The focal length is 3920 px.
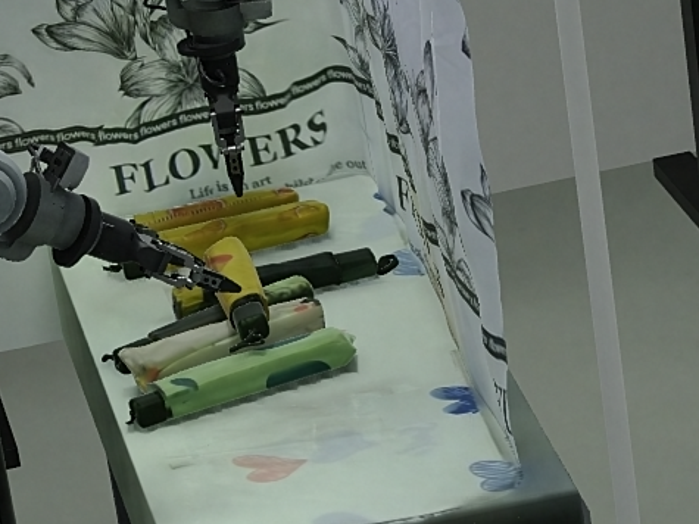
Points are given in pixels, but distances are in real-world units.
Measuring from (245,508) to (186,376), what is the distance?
28.6 centimetres

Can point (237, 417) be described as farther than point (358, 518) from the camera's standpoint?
Yes

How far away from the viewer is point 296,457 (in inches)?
169.90

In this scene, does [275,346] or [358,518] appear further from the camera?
[275,346]

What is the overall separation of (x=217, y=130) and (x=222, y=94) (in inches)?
1.72

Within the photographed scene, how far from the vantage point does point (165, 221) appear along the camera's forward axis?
491.7 cm

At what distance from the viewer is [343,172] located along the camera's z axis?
200.55 inches

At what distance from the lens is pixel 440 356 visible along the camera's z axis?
14.805 ft

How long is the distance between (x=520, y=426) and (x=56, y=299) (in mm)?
971

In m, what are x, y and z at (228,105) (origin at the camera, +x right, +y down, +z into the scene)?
(-0.146, -0.190, 4.756)

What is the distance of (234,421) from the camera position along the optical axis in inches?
174.16

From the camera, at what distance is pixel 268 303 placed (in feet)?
15.252

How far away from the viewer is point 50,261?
505.2 centimetres

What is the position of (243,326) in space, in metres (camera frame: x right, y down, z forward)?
(-0.121, 0.073, 4.473)

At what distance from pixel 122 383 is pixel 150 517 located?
34.6cm

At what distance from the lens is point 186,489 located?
14.031 ft

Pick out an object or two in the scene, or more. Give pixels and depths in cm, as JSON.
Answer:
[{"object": "dotted green sleeve", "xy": [178, 390], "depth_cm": 443.2}, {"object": "black umbrella", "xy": [243, 314], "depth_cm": 448.8}]

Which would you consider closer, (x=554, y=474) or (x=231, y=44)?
(x=554, y=474)
